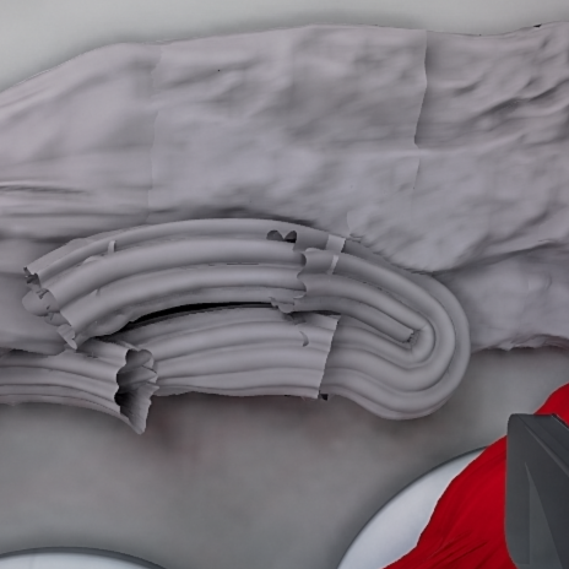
I need the approach-axis distance from the fingertips to the grey scarf at (237, 207).
[A] 5.7 in [B] 3.6 in
[A]
the move, not forward, that aims the claw at the grey scarf at (237, 207)?
[A] 0.1 in right, then 1.2 in down [B] 0.1 in right, then 1.2 in up
[B]
How should I move — left/right, up/down — so the gripper aims at the spot at (559, 82)?
[A] 4.6 in left, then 2.9 in up [B] 4.6 in left, then 2.9 in down [C] 4.6 in right, then 2.9 in down [D] 4.6 in right, then 2.9 in up
[D]
Gripper-frame vertical error to the spot at (234, 223)?
[A] 1.0 in up [B] 1.0 in down
[A]
pointing line of jaws within 2 in of the spot at (305, 307)
[A] Yes [B] No
[A]
How much more must the gripper move forward for its fingers to be level with the spot at (234, 223)?
[A] 5.5 in [B] 3.0 in
[A]
